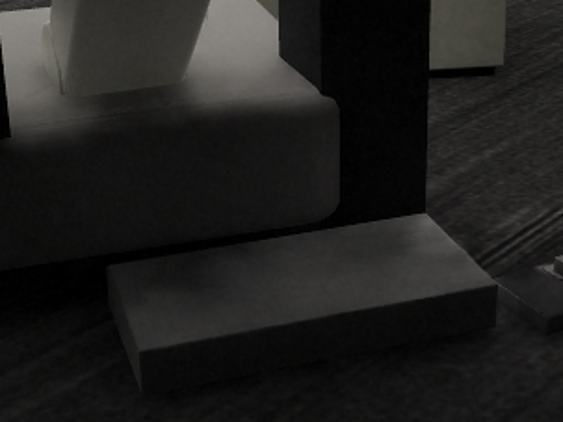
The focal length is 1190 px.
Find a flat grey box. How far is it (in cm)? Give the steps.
Pixel: (220, 324)
Edges: (119, 331), (482, 271)
Apparent size = √((482 - 119)² + (331 - 271)²) = 368 px
True size ≈ 40.7 cm
Depth = focal length · true size / apparent size = 1190 · 40.7 / 368 = 131.6 cm
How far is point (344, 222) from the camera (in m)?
1.454
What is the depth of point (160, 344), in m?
1.198
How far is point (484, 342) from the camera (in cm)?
128.4
